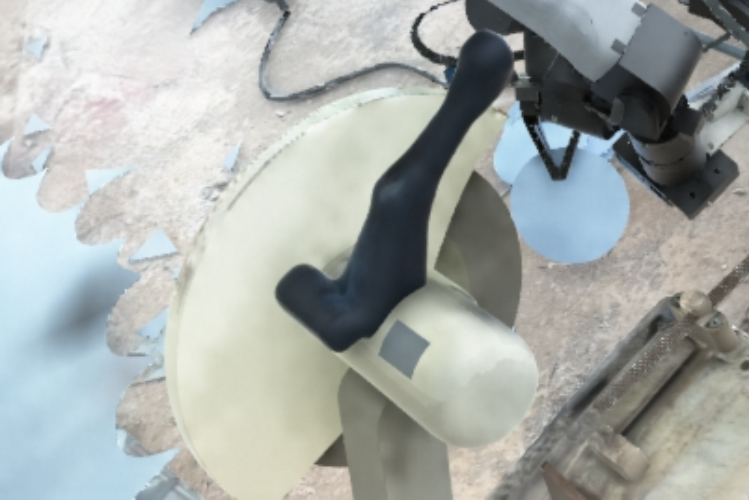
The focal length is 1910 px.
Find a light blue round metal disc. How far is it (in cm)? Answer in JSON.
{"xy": [582, 211], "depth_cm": 186.9}
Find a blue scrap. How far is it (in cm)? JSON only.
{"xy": [218, 0], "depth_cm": 258.2}
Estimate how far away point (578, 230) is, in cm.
187.4
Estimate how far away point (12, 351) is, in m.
2.173
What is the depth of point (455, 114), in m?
1.391
